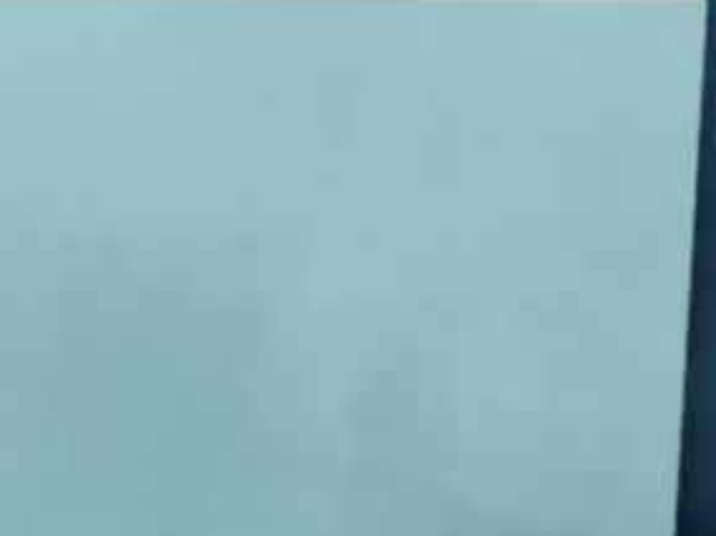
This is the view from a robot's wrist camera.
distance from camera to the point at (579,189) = 14 cm.
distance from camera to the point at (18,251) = 14 cm.
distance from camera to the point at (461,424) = 14 cm.
